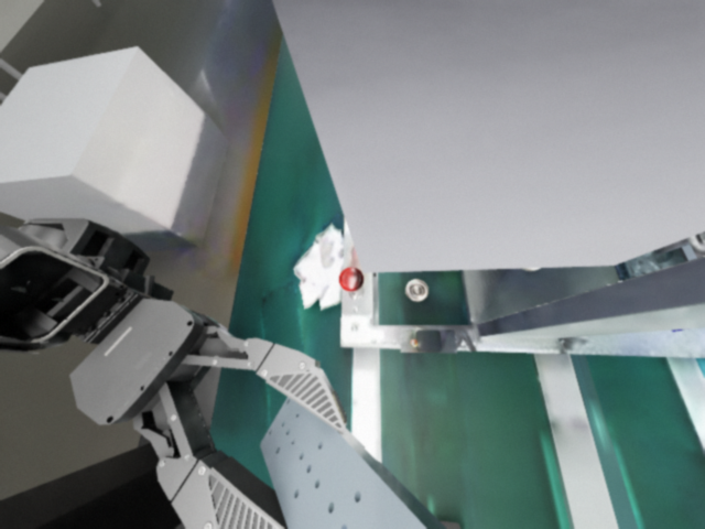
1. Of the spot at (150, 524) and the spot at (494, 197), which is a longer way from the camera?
the spot at (150, 524)
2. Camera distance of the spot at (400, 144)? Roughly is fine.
5 cm
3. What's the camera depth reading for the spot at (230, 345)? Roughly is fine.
18 cm
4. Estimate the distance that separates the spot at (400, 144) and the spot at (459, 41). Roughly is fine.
2 cm
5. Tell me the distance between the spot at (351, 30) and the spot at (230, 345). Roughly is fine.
20 cm
